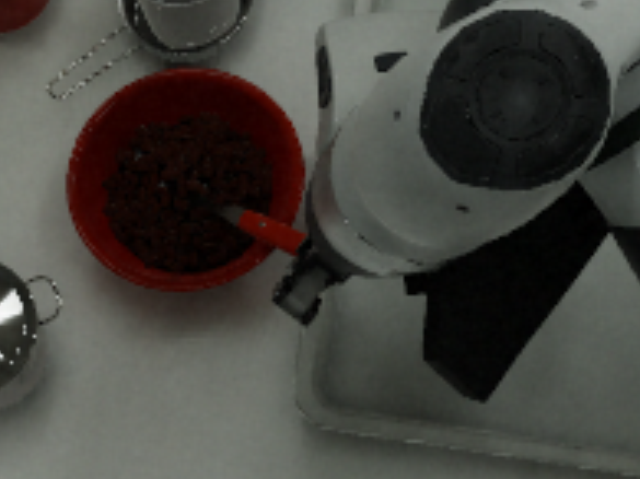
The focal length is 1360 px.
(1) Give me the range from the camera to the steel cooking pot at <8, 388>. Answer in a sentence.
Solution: That's 35.4 in.
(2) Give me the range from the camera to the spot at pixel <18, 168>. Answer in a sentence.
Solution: That's 39.3 in.
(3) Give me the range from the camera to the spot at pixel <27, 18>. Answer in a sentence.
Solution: That's 40.4 in.
